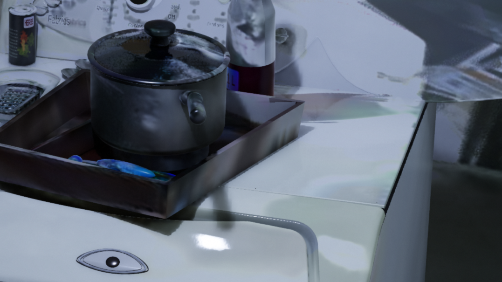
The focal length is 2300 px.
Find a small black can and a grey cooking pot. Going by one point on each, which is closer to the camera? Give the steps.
Small black can: at (25, 55), depth ≈ 353.4 cm
Grey cooking pot: at (113, 120), depth ≈ 314.3 cm
Depths: 314.3 < 353.4
Closer to the camera: grey cooking pot
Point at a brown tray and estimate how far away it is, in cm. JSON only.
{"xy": [30, 162], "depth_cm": 312.5}
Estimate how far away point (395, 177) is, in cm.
320.4
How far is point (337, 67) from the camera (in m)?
3.48
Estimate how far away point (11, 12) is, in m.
3.51
